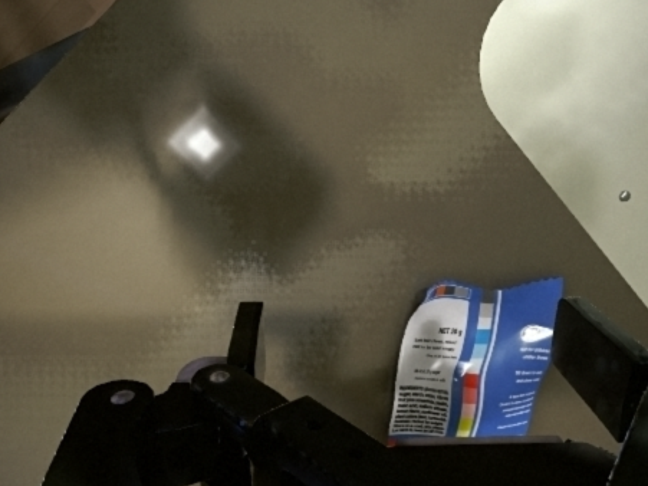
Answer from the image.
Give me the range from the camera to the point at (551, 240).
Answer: about 0.232m
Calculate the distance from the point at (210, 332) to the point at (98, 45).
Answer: about 0.126m
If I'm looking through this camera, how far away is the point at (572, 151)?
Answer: about 0.447m
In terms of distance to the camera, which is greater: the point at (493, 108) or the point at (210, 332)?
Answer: the point at (493, 108)
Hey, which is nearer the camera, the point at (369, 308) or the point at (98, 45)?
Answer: the point at (98, 45)
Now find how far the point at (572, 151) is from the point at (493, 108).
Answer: about 0.079m
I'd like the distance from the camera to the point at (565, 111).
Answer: about 0.438m
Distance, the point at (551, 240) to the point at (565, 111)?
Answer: about 0.253m
